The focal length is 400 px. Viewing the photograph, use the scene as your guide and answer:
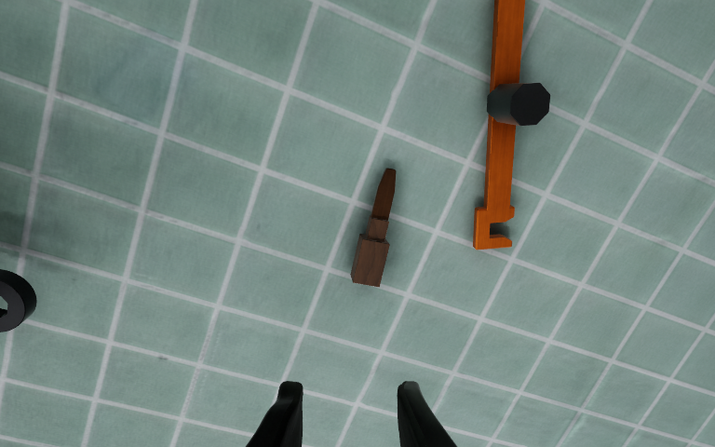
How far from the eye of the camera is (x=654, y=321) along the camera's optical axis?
245 mm

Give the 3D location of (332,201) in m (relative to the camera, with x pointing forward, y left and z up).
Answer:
(0.203, 0.012, 0.011)

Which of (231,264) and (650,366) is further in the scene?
(650,366)

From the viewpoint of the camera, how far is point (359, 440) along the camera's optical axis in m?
0.253

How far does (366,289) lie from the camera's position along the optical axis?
0.220m

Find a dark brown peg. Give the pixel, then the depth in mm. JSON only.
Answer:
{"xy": [368, 262], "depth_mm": 200}

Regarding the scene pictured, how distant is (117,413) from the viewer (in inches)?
9.04

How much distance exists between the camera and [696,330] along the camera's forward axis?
250mm

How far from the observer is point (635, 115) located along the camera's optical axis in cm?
20.3

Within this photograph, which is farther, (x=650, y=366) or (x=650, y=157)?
(x=650, y=366)

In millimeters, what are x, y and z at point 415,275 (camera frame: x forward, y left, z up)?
(220, -32, -28)

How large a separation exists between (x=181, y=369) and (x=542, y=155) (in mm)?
225

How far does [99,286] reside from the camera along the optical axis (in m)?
0.204

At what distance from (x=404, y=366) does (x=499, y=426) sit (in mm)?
81

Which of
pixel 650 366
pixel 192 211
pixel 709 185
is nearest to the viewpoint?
pixel 192 211

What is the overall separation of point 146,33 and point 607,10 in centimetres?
20.6

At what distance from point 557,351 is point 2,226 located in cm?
30.3

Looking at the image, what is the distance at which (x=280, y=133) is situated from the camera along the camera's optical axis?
19.0 cm
